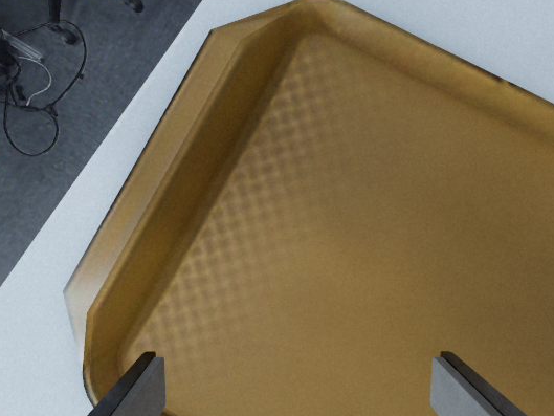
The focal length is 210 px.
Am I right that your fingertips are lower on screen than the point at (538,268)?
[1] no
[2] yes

2

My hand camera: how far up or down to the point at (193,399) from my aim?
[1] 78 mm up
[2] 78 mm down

2

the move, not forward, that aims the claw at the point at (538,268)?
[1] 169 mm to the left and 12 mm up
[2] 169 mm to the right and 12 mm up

2

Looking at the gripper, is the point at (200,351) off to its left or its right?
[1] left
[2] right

1

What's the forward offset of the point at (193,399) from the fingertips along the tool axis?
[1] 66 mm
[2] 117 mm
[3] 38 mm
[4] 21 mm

1

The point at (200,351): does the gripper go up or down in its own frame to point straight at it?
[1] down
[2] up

1

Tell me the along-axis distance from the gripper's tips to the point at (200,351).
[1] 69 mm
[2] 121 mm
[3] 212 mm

1

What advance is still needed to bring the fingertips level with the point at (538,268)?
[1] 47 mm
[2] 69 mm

2

